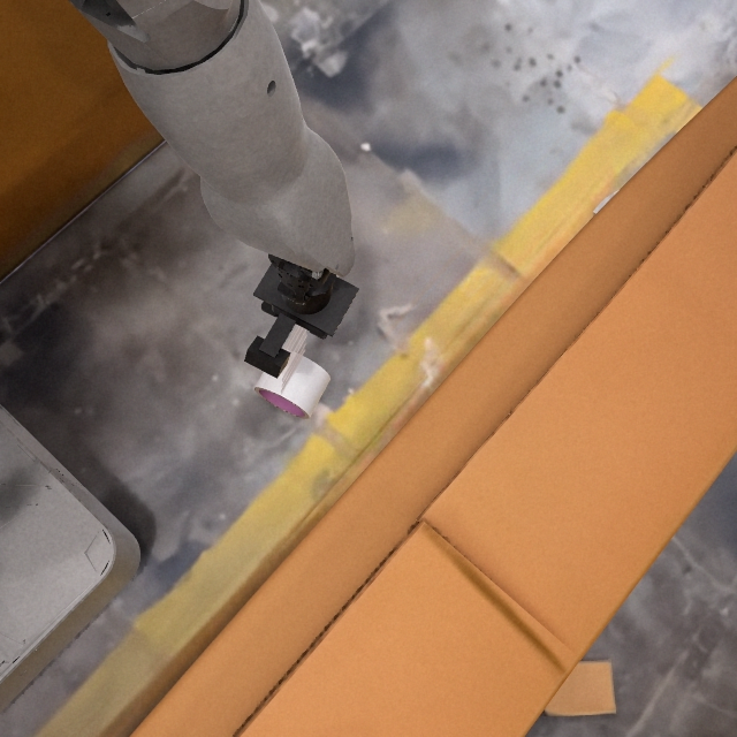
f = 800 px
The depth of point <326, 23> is 1.55 m.
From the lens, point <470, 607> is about 0.56 m away.
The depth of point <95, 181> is 1.35 m.
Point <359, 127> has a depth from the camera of 1.50 m.
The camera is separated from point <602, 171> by 1.53 m.
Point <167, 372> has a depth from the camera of 1.34 m.
